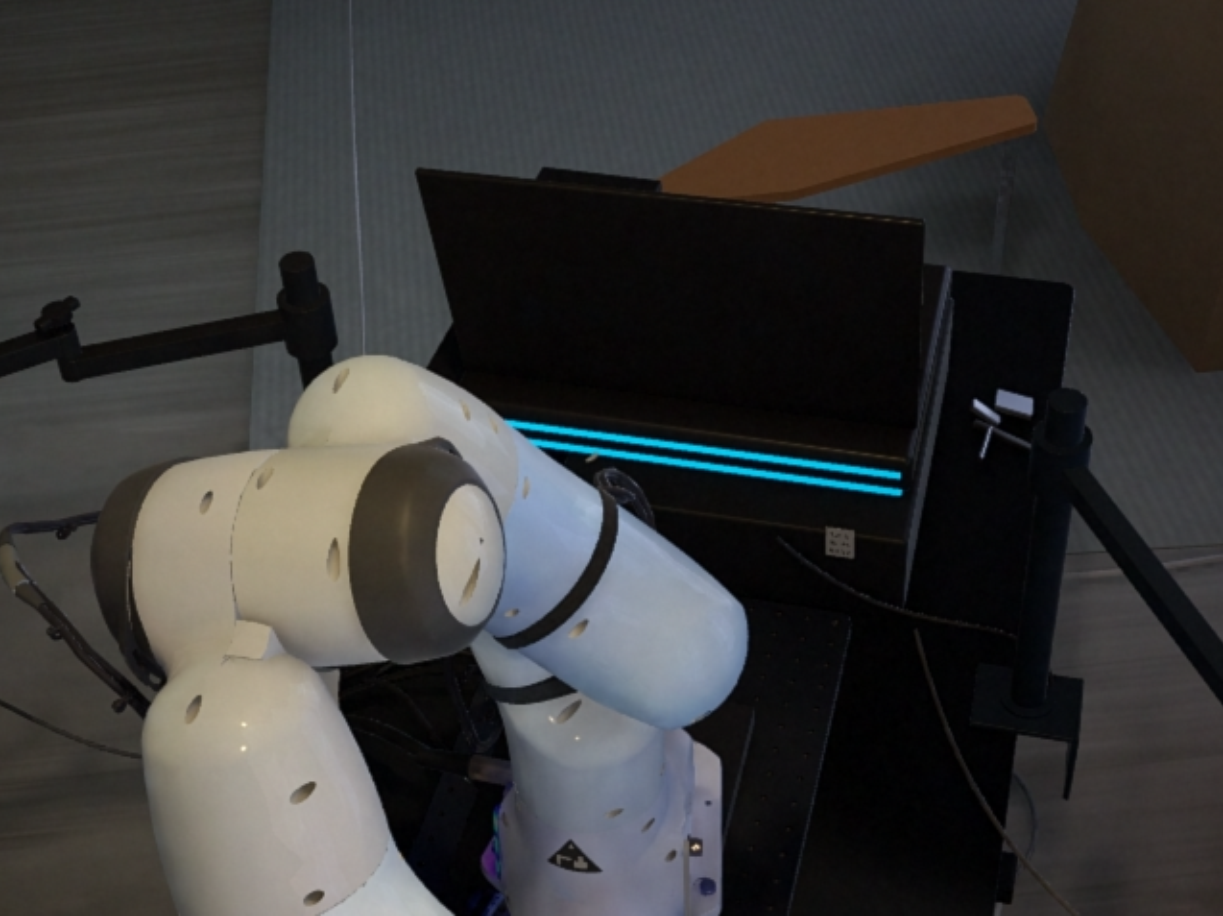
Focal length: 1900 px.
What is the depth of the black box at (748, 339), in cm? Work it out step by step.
Physical size ≈ 45.4 cm
Endpoints: (449, 309), (936, 359)
Size in pixels = √((936 − 449)² + (359 − 309)²) = 490 px
Distance = focal length × physical size ÷ size in pixels = 1900 × 45.4 ÷ 490 = 176.0 cm
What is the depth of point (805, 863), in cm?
151.5
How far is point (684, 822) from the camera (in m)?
1.393
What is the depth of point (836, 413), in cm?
170.0
